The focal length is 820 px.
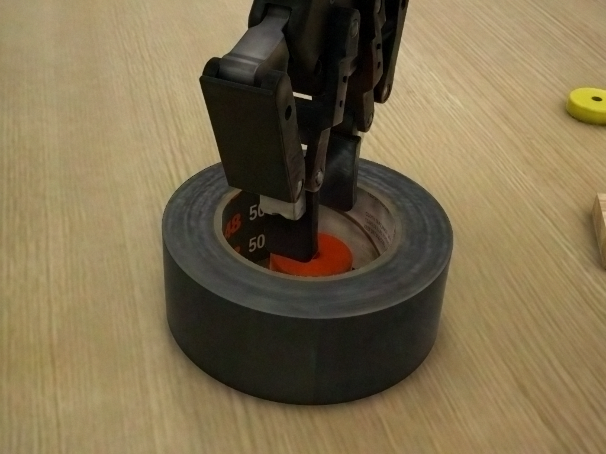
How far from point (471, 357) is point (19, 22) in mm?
464

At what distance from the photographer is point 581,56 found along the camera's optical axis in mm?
651

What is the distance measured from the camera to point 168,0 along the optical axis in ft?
2.305

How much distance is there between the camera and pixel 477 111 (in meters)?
0.563

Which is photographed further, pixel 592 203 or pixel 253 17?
pixel 592 203

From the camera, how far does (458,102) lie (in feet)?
1.879

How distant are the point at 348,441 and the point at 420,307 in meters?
0.060

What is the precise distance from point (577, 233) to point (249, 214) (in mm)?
185

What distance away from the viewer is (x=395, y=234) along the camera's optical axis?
1.168 ft

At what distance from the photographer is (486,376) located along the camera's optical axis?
1.169 ft

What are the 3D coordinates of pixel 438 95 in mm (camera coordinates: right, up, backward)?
(95, 93, -580)

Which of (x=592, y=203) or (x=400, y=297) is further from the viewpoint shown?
(x=592, y=203)

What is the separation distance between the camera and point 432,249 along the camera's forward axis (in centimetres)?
34.8

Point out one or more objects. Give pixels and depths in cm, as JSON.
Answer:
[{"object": "yellow disc", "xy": [584, 100], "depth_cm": 56.0}]

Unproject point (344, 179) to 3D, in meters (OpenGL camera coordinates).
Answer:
(0.018, 0.021, -0.367)

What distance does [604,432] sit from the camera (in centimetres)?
33.4

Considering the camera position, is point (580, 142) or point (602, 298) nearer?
point (602, 298)

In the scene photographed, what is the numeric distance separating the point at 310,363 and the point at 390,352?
3.4 centimetres
